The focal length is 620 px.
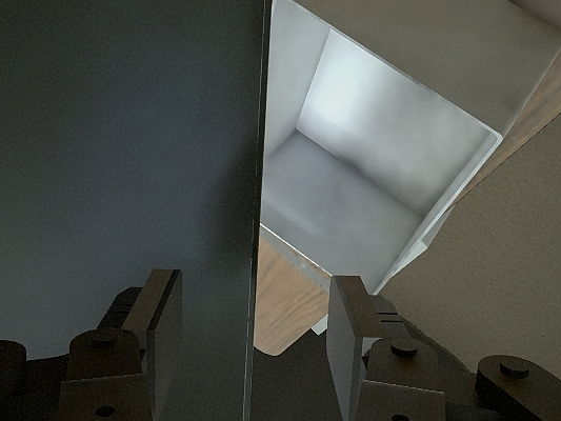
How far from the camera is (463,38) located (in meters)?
0.264

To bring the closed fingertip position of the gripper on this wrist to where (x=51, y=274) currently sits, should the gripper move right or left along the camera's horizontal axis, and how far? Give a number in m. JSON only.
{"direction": "left", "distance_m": 0.057}

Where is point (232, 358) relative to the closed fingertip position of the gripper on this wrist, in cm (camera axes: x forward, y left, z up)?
(2.7, 0.8, -1.7)

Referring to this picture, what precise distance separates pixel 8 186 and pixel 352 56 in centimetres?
23.8

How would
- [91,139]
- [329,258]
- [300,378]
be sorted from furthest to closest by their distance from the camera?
[300,378] > [329,258] > [91,139]

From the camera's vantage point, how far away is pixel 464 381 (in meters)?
0.114

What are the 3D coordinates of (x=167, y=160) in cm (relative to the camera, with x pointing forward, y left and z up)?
(16.3, 3.0, 1.3)

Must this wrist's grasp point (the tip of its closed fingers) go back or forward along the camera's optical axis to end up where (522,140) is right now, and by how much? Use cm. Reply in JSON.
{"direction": "forward", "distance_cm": 17.6}

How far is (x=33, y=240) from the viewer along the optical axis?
0.550ft

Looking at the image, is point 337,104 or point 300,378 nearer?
point 337,104

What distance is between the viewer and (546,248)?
155.3cm

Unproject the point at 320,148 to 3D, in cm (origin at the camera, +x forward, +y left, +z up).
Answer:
(42.1, -2.7, 4.2)

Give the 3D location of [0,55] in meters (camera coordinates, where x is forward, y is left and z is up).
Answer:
(0.154, 0.069, 0.038)

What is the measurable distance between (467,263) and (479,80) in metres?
1.581

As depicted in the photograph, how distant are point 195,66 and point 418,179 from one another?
0.845 ft

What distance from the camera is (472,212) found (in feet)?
5.302

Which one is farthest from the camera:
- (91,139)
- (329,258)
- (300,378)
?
(300,378)

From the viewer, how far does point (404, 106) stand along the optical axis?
35.8cm

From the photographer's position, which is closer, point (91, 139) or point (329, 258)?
point (91, 139)

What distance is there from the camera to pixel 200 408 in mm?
185

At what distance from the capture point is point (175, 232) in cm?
16.9

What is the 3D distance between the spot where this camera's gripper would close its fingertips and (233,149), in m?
0.044

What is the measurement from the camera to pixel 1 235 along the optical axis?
167mm

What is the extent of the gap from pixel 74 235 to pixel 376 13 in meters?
0.160

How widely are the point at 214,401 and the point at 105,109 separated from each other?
90 millimetres

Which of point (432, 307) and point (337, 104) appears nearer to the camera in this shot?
point (337, 104)

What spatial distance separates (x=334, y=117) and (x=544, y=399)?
12.21 inches
